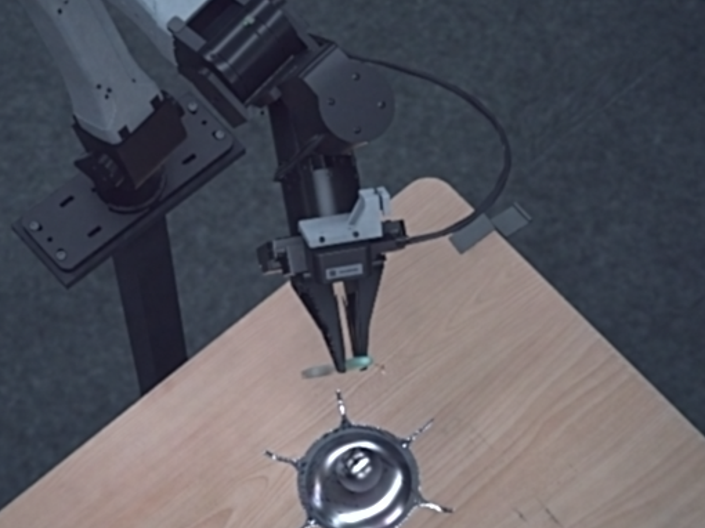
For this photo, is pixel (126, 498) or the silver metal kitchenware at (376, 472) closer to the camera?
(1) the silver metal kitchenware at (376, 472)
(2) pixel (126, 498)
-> (1)
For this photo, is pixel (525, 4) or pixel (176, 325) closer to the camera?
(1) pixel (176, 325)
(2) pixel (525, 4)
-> (1)
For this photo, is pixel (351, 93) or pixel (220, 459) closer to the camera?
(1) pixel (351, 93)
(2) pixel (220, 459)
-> (1)
